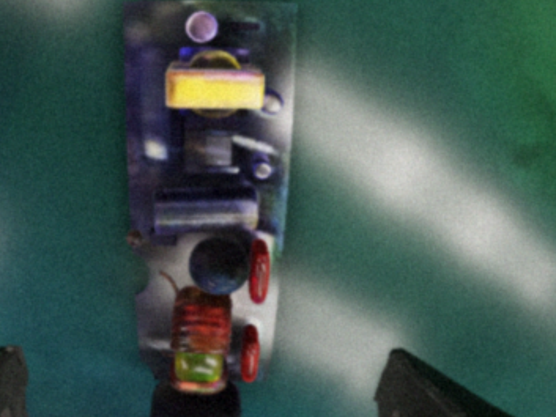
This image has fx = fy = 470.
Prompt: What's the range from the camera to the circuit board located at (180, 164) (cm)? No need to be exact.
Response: 18 centimetres or so.

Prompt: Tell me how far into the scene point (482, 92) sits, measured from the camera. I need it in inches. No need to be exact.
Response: I'd say 7 inches.

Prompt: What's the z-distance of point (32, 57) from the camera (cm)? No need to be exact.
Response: Estimated at 15 centimetres.

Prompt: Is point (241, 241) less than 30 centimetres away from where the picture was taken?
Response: yes

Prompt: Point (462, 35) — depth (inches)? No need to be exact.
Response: Approximately 7 inches.

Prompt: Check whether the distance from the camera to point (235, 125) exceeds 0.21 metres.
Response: no

